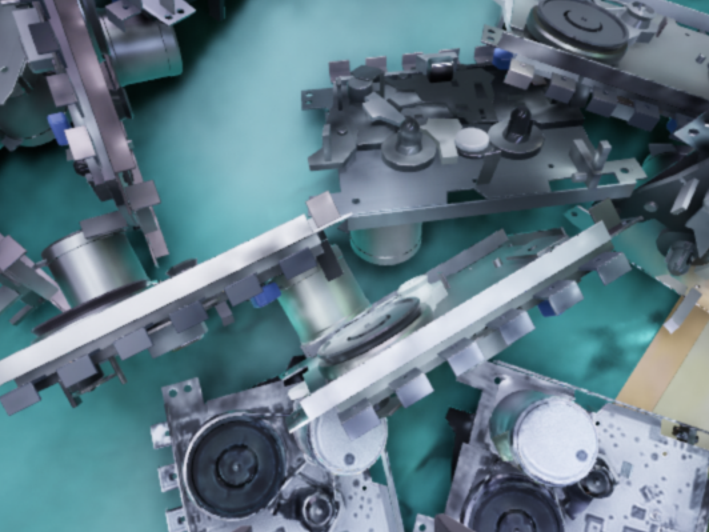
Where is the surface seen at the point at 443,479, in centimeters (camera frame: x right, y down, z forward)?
(3.9, 9.3, 22.7)

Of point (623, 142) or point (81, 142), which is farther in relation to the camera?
point (623, 142)

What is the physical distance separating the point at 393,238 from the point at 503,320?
0.071 metres

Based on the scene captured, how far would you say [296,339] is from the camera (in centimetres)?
23.3

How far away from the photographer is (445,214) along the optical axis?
19.2 cm

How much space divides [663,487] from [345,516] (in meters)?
0.132

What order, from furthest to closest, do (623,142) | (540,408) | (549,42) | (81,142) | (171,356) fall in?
1. (623,142)
2. (171,356)
3. (549,42)
4. (540,408)
5. (81,142)

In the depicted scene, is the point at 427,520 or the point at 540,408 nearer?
the point at 540,408

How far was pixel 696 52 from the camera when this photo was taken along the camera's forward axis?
23.8 centimetres

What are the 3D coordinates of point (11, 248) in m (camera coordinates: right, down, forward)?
(-0.105, -0.005, 0.160)

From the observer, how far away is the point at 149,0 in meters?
0.207

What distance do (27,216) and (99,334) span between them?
12.3cm

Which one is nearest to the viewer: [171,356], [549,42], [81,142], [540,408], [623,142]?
[81,142]

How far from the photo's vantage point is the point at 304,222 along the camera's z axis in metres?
0.154

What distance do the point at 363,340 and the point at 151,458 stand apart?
0.430 feet

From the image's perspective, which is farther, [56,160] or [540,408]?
[56,160]

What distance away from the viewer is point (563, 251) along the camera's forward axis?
6.16 inches

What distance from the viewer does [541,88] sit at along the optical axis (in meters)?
0.228

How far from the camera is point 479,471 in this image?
8.52 inches

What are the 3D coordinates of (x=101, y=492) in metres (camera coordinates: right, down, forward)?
(-0.108, 0.097, 0.221)

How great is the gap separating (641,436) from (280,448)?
150 mm

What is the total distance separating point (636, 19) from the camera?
0.228m

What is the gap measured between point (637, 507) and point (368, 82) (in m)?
0.208
